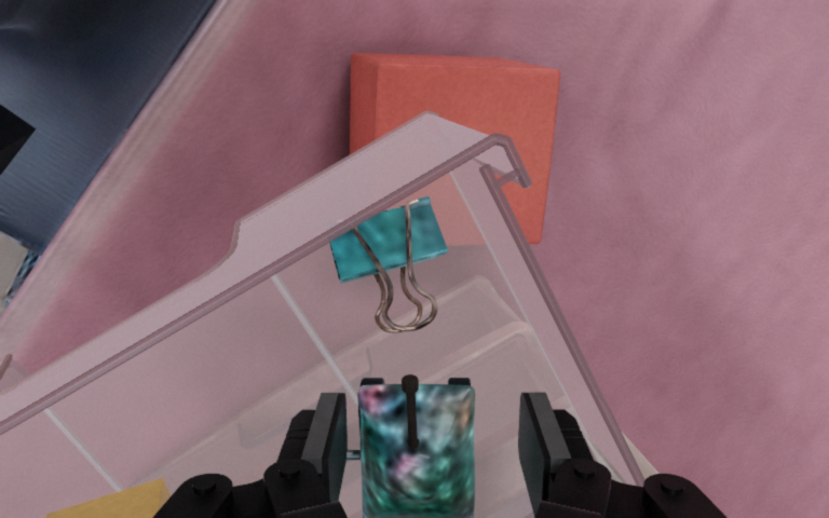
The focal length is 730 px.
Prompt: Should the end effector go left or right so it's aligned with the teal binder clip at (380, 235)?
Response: left

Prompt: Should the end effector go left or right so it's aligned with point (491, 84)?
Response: right

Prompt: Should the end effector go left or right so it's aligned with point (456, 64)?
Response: right

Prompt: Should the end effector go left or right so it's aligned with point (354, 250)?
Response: left

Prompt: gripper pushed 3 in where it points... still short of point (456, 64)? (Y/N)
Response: Y

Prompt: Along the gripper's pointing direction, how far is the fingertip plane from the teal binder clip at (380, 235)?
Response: 1.3 cm

